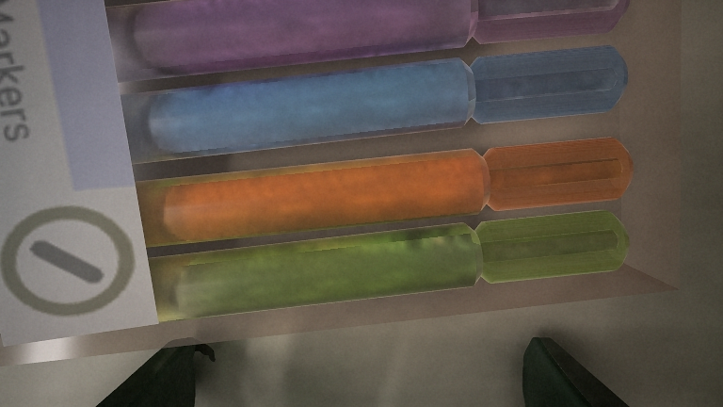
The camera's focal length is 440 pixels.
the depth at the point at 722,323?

around 0.105 meters

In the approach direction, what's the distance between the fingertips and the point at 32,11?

around 0.015 meters

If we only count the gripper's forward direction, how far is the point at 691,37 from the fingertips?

around 0.033 meters

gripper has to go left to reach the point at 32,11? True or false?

true

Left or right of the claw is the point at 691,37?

right

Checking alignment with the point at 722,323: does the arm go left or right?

right

